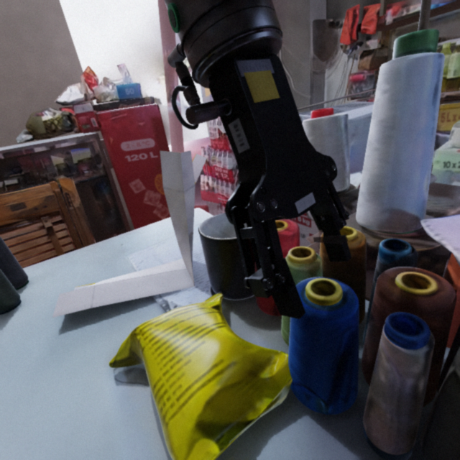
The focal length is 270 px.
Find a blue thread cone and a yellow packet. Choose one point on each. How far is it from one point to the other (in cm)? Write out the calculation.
Blue thread cone: at (322, 364), depth ≈ 19.0 cm
Yellow packet: at (226, 390), depth ≈ 20.6 cm
Difference across the image ≈ 7.4 cm
Depth difference = 20.6 - 19.0 = 1.6 cm
Straight-line distance = sqrt(difference across the image^2 + depth difference^2) = sqrt(7.4^2 + 1.6^2) = 7.6 cm
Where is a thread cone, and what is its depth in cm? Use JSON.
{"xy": [395, 439], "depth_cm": 17.2}
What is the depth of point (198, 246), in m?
0.50
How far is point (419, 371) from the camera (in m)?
0.15
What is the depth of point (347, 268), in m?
0.25
